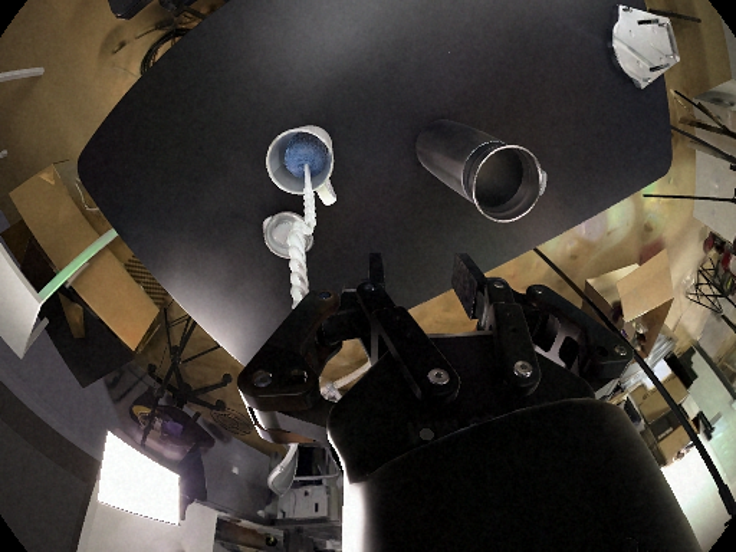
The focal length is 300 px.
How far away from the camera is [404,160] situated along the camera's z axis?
476 mm

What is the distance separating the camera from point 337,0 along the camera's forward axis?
320mm

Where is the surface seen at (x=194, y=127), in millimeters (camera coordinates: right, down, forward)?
(-291, -250, 407)

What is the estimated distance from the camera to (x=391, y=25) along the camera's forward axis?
349 mm

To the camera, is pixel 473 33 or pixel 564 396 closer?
pixel 564 396

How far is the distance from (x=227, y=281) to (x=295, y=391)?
1.871 feet

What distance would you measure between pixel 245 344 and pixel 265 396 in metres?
0.675

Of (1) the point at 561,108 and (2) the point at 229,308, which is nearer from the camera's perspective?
(1) the point at 561,108

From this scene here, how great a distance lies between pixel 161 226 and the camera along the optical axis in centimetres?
49.6

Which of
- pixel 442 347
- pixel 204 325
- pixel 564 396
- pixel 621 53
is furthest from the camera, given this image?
pixel 204 325

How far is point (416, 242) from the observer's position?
22.18 inches

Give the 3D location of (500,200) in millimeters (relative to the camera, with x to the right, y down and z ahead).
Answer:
(160, -91, 333)

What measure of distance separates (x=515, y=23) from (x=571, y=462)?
0.591 metres

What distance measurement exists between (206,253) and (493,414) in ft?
1.948

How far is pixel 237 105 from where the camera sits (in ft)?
1.310

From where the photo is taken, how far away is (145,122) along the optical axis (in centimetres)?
38.4

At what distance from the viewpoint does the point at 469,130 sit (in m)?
0.332
